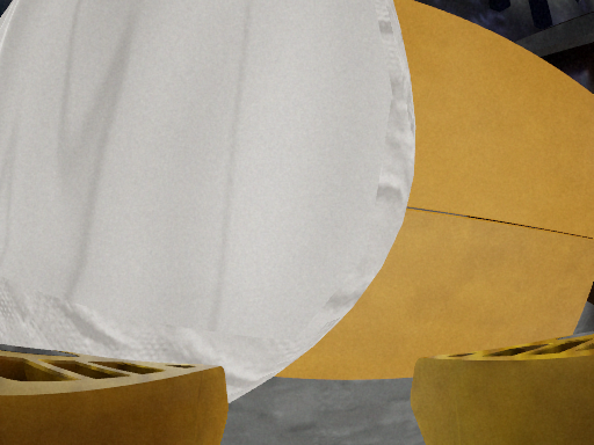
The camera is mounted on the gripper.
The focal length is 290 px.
Q1. Could you estimate how far the surface at [269, 36] is from the camera?
A1. Roughly 154 millimetres

Q2. Could you work out the distance between the surface at [269, 36] and the surface at [179, 308]?
A2. Roughly 170 millimetres

Q3. depth from camera for the surface at [370, 5]
A3. Roughly 137 millimetres

Q4. Which is closer to where the photo was taken from, the surface at [210, 422] or the surface at [179, 308]?
A4. The surface at [210, 422]

Q5. What distance is the surface at [69, 23] from the camera at?
A5. Roughly 130 millimetres

Q6. distance from the surface at [69, 23] to the surface at [370, 5]?
A6. Roughly 210 millimetres

